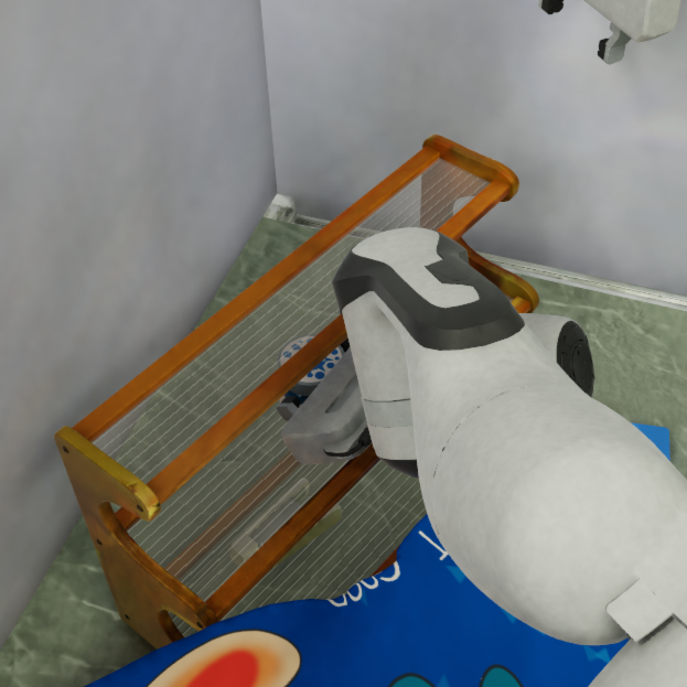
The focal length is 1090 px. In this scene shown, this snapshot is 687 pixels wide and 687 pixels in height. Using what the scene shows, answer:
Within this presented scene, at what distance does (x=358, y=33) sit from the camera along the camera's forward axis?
1.303 meters

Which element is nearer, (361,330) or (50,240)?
(361,330)

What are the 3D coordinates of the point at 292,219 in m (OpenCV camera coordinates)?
(-0.070, -0.171, 1.507)

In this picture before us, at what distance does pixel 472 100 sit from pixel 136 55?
17.54 inches

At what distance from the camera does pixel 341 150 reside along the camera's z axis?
144.3 centimetres

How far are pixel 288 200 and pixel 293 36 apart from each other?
260mm

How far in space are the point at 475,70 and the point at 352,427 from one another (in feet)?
1.896

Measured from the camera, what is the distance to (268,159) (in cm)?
147.2

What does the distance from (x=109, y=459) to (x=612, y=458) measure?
48.1cm

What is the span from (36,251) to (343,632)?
1.394ft

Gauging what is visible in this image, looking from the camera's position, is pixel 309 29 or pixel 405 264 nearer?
pixel 405 264

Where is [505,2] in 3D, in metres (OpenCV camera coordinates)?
(0.181, -0.380, 1.213)

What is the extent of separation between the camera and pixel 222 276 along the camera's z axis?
1.412 m

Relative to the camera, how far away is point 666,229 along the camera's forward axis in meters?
1.360

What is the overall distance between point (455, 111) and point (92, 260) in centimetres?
51.3

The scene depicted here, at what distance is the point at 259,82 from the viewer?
4.511 ft

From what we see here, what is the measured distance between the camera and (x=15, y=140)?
89.2 cm

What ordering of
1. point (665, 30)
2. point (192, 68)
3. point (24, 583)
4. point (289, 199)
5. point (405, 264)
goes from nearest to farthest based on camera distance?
point (405, 264)
point (665, 30)
point (24, 583)
point (192, 68)
point (289, 199)

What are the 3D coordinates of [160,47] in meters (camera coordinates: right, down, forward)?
(-0.184, -0.298, 1.097)

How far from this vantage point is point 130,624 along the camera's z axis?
42.07 inches

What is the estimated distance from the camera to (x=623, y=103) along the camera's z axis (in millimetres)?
1255

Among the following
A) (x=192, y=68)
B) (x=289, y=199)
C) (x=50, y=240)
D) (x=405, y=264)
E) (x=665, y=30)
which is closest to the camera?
(x=405, y=264)

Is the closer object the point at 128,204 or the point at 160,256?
the point at 128,204
